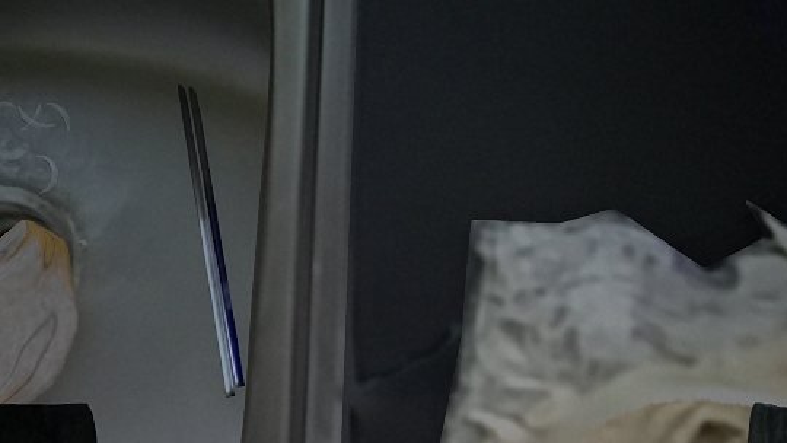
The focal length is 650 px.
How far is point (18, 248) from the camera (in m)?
0.408
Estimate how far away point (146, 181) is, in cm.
43.6
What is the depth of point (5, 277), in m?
0.399
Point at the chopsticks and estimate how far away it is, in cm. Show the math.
Location: (201, 207)
Opposite edges: (181, 84), (230, 396)
Size in the image = √((230 - 181)² + (396 - 84)²) = 316 px
True size ≈ 21.2 cm
Distance from the camera = focal length × true size / size in the image = 650 × 21.2 / 316 = 43.6 cm
